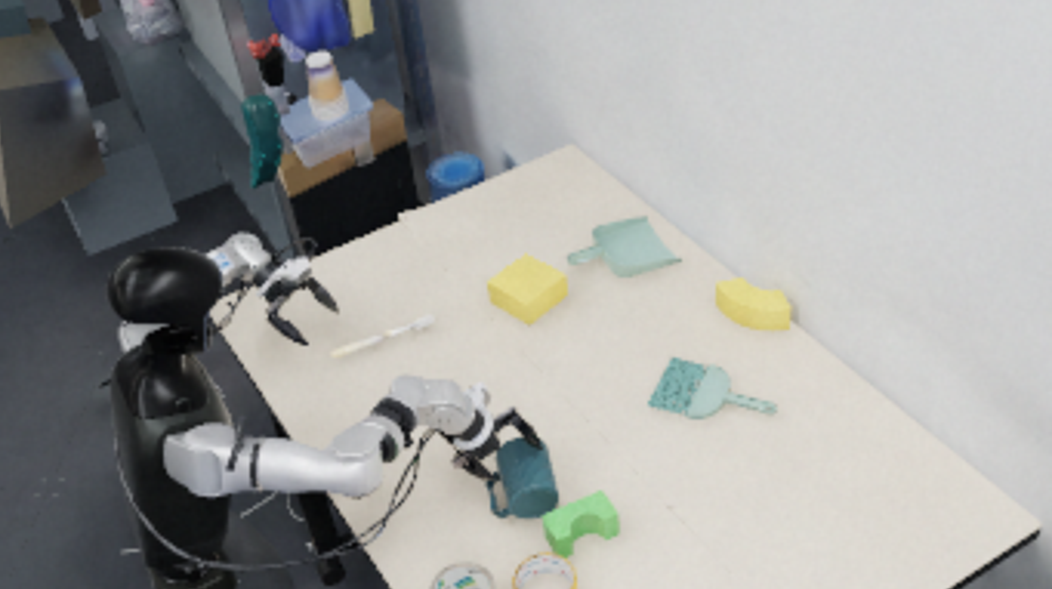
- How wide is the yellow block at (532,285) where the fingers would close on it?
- 12 cm
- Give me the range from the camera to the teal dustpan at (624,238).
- 226 cm
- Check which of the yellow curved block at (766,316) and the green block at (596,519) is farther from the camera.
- the yellow curved block
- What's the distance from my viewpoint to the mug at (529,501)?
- 176 cm
